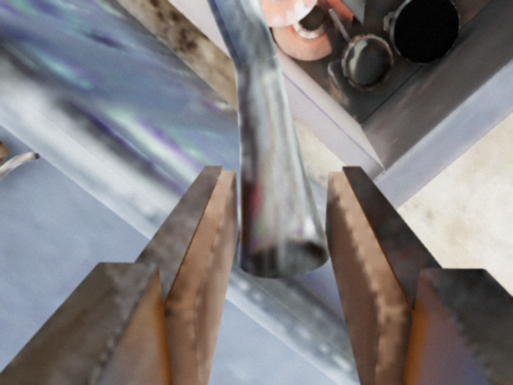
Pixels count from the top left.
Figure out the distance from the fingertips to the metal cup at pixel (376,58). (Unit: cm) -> Approximately 22.0cm
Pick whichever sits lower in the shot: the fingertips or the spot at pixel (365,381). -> The spot at pixel (365,381)
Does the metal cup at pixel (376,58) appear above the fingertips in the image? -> Yes
